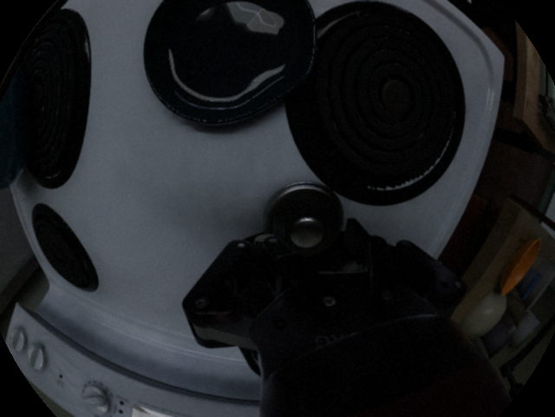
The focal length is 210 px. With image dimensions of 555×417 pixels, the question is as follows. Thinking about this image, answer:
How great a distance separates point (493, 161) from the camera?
1.024 m

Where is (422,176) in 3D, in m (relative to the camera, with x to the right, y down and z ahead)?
(0.148, -0.032, 0.176)

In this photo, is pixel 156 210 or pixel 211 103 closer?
pixel 211 103

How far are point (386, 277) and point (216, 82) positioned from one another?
0.550ft

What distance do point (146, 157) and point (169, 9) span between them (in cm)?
13.3

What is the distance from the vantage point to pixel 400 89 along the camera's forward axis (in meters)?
0.132

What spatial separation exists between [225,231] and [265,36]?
176 millimetres

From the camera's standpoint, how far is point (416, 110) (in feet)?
0.453

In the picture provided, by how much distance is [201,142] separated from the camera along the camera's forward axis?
160 mm

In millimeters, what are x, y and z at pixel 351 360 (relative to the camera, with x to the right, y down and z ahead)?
(16, 32, 34)

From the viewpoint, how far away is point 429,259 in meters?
0.099

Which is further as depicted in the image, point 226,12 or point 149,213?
point 149,213

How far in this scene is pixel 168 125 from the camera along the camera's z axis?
15.2cm

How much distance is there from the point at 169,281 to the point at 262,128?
8.70 inches

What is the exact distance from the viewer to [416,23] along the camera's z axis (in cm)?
10.2

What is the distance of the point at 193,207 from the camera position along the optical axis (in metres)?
0.188

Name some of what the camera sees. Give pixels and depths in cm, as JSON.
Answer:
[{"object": "upturned pale bowl", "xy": [484, 316], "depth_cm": 29.9}, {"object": "orange bowl", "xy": [504, 277], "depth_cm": 26.9}]

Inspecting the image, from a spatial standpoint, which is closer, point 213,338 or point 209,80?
point 213,338
